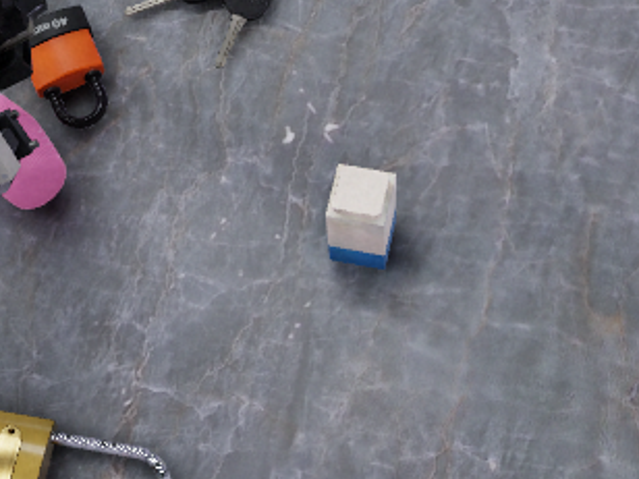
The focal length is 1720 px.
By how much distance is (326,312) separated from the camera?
0.954m

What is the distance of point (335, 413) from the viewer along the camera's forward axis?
929 mm

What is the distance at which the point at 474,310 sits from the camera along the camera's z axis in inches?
37.44

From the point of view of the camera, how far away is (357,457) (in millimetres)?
918

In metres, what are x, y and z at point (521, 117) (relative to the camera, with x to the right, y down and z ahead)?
(0.117, -0.070, 1.000)

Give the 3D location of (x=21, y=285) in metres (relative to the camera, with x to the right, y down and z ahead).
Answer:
(-0.169, 0.026, 0.969)

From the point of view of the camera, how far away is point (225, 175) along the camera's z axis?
3.257 feet

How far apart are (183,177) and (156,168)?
0.017m

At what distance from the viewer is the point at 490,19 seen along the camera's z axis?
3.375 feet

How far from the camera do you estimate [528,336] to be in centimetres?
94.3

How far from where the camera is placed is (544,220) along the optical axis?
38.27 inches

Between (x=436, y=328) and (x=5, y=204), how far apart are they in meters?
0.260

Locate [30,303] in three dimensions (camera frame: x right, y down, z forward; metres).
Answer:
(-0.163, 0.036, 0.964)

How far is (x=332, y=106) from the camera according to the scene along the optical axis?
1.009 meters
